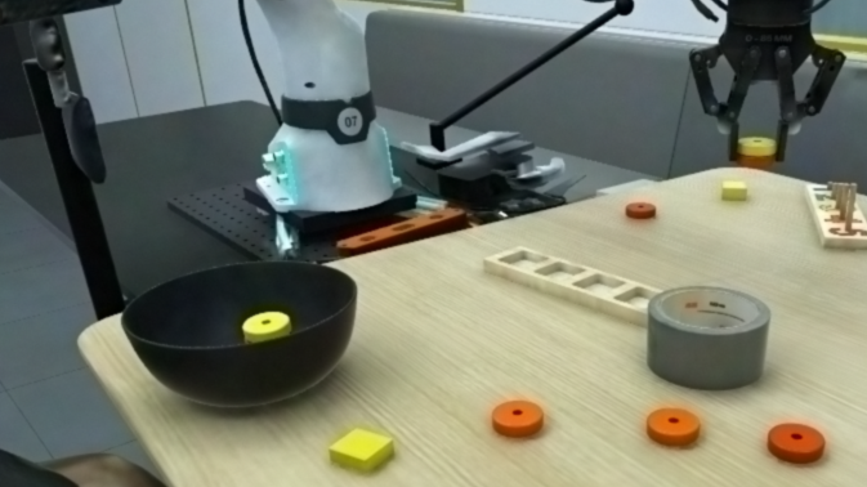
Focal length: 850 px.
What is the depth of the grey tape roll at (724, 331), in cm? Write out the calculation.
Actual size ≈ 9.2 cm
Edges: (646, 338), (767, 338)
Size in the image = 767 - 646 = 121 px
Depth = focal length · actual size / size in the image = 850 · 9.2 / 121 = 64.6 cm
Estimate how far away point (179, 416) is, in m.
0.626
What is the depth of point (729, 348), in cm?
63.3
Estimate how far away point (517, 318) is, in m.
0.775
